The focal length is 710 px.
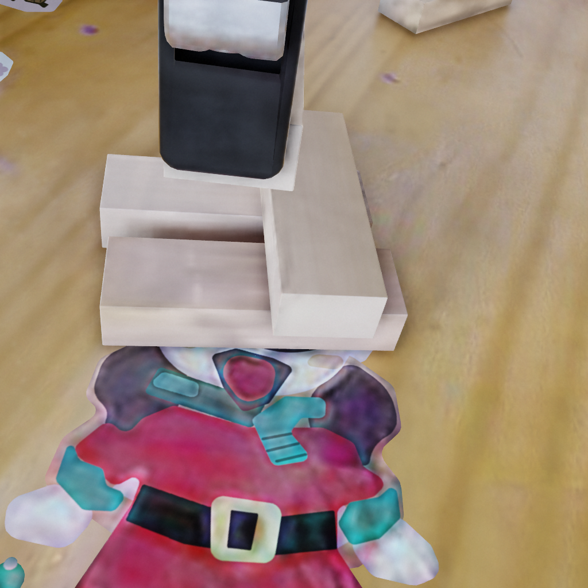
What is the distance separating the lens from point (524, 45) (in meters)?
0.332

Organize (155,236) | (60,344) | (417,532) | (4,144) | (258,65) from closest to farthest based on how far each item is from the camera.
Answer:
1. (258,65)
2. (417,532)
3. (60,344)
4. (155,236)
5. (4,144)

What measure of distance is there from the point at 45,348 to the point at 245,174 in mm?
79

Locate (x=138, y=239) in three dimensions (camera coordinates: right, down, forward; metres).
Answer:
(-0.040, -0.014, 0.182)

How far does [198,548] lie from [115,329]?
56 mm

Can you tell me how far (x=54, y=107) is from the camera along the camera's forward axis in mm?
242

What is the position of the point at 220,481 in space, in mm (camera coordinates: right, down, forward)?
(-16, 41, 155)

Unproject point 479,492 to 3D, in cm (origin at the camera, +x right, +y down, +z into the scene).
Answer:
(4.3, 4.6, 16.3)

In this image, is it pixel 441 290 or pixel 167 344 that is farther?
pixel 441 290

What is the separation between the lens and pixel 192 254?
18.1cm

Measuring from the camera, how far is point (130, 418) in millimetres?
163

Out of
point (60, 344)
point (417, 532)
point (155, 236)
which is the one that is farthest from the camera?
point (155, 236)

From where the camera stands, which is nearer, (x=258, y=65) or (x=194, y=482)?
(x=258, y=65)

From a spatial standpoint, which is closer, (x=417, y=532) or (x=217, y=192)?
(x=417, y=532)

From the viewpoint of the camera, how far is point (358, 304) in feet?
0.527

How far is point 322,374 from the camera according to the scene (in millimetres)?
180

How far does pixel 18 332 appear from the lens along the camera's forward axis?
0.574 ft

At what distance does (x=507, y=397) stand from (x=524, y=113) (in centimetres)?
14.9

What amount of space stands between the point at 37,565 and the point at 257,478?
0.048 meters

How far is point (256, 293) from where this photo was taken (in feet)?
0.574

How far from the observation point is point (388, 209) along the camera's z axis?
0.231m

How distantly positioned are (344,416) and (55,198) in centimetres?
10.8
